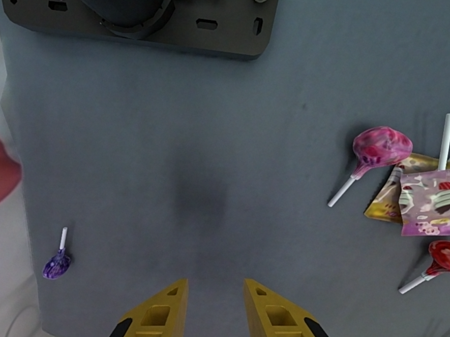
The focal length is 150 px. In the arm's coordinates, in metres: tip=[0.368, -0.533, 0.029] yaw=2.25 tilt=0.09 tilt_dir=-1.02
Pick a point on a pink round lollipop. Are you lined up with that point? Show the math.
Pink round lollipop: at (379, 150)
Going straight down, the gripper lands at: (219, 217)
Gap right in the image ≈ 0.114 m
Gap up in the image ≈ 0.083 m
Image right, in the arm's axes = (cos(yaw), sin(yaw)) = (cos(2.25), sin(2.25)) = (-0.628, 0.778)
Image up, in the arm's axes = (-sin(yaw), cos(yaw)) = (-0.778, -0.628)
Move = gap right × image right + gap up × image up = 0.114 × (-0.628, 0.778) + 0.083 × (-0.778, -0.628) = (-0.136, 0.037) m
Target = tip + move = (0.368, -0.533) + (-0.136, 0.037) = (0.232, -0.496) m
Distance to move = √((-0.136)² + 0.037²) = 0.141 m
Lined up (within 0.02 m)? 0.141 ≥ 0.02, so no
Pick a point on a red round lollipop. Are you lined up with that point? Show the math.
Red round lollipop: at (443, 260)
Going straight down, the gripper lands at: (219, 217)
Gap right in the image ≈ 0.201 m
Gap up in the image ≈ -0.018 m
Image right, in the arm's axes = (cos(yaw), sin(yaw)) = (cos(2.25), sin(2.25)) = (-0.628, 0.778)
Image up, in the arm's axes = (-sin(yaw), cos(yaw)) = (-0.778, -0.628)
Move = gap right × image right + gap up × image up = 0.201 × (-0.628, 0.778) + (-0.018) × (-0.778, -0.628) = (-0.112, 0.168) m
Target = tip + move = (0.368, -0.533) + (-0.112, 0.168) = (0.256, -0.365) m
Distance to move = √((-0.112)² + 0.168²) = 0.202 m
Lined up (within 0.02 m)? 0.202 ≥ 0.02, so no
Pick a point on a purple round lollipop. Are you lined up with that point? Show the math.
Purple round lollipop: at (56, 267)
Going straight down, the gripper lands at: (219, 217)
Gap right in the image ≈ -0.195 m
Gap up in the image ≈ -0.068 m
Image right, in the arm's axes = (cos(yaw), sin(yaw)) = (cos(2.25), sin(2.25)) = (-0.628, 0.778)
Image up, in the arm's axes = (-sin(yaw), cos(yaw)) = (-0.778, -0.628)
Move = gap right × image right + gap up × image up = -0.195 × (-0.628, 0.778) + (-0.068) × (-0.778, -0.628) = (0.175, -0.109) m
Target = tip + move = (0.368, -0.533) + (0.175, -0.109) = (0.543, -0.642) m
Distance to move = √(0.175² + (-0.109)²) = 0.206 m
Lined up (within 0.02 m)? 0.206 ≥ 0.02, so no
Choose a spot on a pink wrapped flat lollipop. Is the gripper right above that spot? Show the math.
Pink wrapped flat lollipop: at (430, 199)
Going straight down, the gripper lands at: (219, 217)
Gap right in the image ≈ 0.171 m
Gap up in the image ≈ 0.041 m
Image right, in the arm's axes = (cos(yaw), sin(yaw)) = (cos(2.25), sin(2.25)) = (-0.628, 0.778)
Image up, in the arm's axes = (-sin(yaw), cos(yaw)) = (-0.778, -0.628)
Move = gap right × image right + gap up × image up = 0.171 × (-0.628, 0.778) + 0.041 × (-0.778, -0.628) = (-0.139, 0.107) m
Target = tip + move = (0.368, -0.533) + (-0.139, 0.107) = (0.229, -0.426) m
Distance to move = √((-0.139)² + 0.107²) = 0.175 m
Lined up (within 0.02 m)? 0.175 ≥ 0.02, so no
